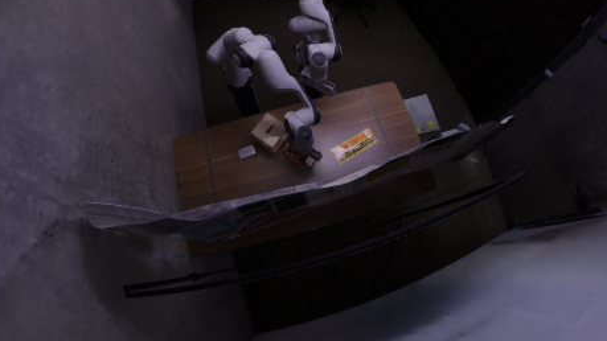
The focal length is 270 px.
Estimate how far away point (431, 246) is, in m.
2.074
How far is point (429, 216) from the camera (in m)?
2.163
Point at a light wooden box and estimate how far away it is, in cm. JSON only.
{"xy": [275, 130], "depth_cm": 148.8}
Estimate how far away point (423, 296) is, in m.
1.591
